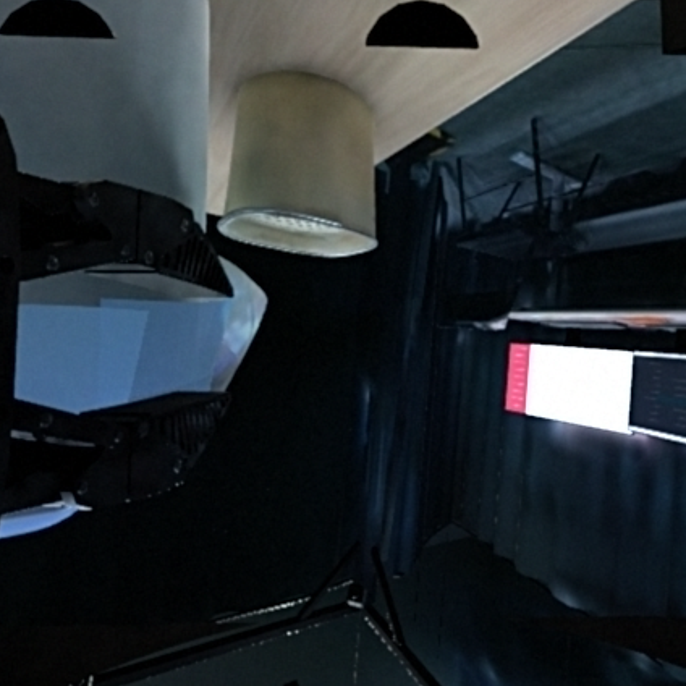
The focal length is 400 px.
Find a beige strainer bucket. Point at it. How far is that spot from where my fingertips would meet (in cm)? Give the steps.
Where the fingertips would meet: at (204, 344), depth ≈ 20.1 cm
Beige strainer bucket: at (295, 133), depth ≈ 34.0 cm
Forward = object depth - fingertip depth = 34.0 - 20.1 = 13.9 cm
Right of the fingertips ≈ 1.5 cm
Down from the fingertips ≈ -17.3 cm
Total distance = √(forward² + right² + down²) = √(13.9² + 1.5² + (-17.3)²) = 22.2 cm
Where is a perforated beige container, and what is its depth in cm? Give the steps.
Pixel: (238, 224)
Opposite edges: (226, 220), (371, 249)
Size in the image = √((371 - 226)² + (249 - 220)²) = 148 px
Actual size ≈ 14.7 cm
Distance = focal length × actual size / size in the image = 400 × 14.7 / 148 = 39.7 cm
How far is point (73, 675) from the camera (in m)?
0.012
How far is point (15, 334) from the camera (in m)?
0.069
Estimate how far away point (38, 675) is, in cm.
1.2
